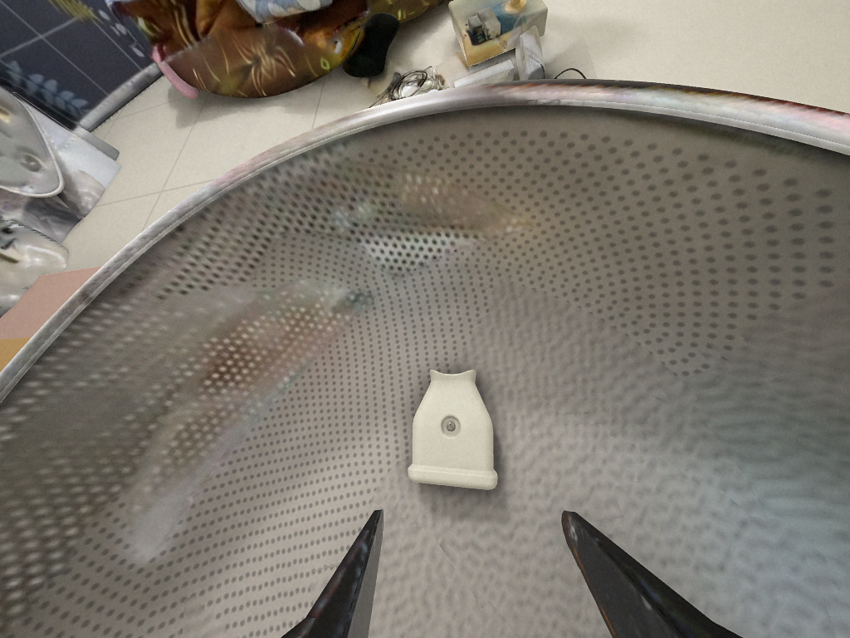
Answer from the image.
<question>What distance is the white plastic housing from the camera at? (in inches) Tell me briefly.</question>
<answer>Roughly 4.4 in from the viewpoint.</answer>
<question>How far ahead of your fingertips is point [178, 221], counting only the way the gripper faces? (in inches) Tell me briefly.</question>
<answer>Still 1.2 in.</answer>
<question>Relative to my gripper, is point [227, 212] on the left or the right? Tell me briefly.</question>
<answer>Going by the photo, left.</answer>
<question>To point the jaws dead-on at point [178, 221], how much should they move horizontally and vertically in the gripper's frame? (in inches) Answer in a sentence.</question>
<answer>It's 4.0 in to the left and 3.3 in up.</answer>
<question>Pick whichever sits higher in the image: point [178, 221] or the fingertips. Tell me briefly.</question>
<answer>Point [178, 221] is higher in the image.</answer>
